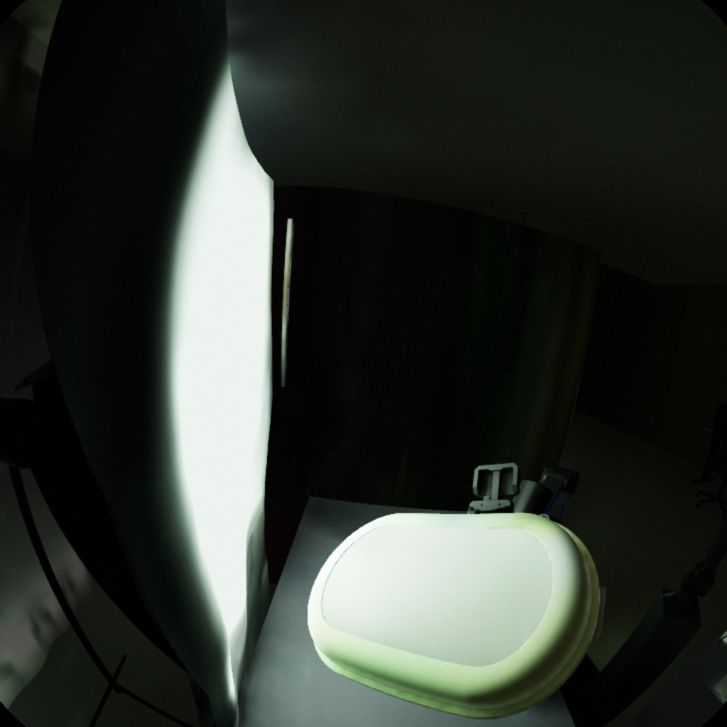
For this image, determine the depth of the basket at pixel (389,618). I need it in metres.
=> 0.25 m
Can you tell if the point at (266,666) is more than 0.8 m away from the camera? Yes or no?
=> no
What's the distance from my viewpoint to the point at (366,506), in metres?
=> 1.07 m
Could you work out the distance between the basket at pixel (389,618) and the point at (534,681), in metres?
=> 0.14 m
In this image, is the point at (299,651) over 0.9 m away from the camera? Yes or no?
=> no
How far away from the viewer does the point at (544,633) sit, in metres?
=> 0.17 m
Estimate the camera's range to the point at (534,681). I need it in metres.
=> 0.15 m
